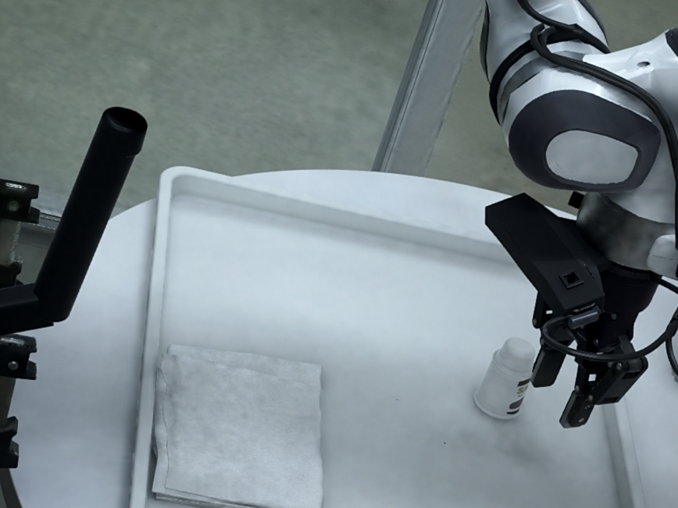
<question>What's the distance to the small white bottle at <508, 360> from the camera position (meters)?</question>
<answer>2.00m, roughly.</answer>
<question>Who's farther from the camera here, point <647, 206> or point <349, 374>?</question>
<answer>Point <349, 374> is farther.</answer>
<question>In the actual world, the small white bottle at <508, 360> is how far from point <401, 222> (meters)?</question>
<answer>It's about 0.26m.</answer>
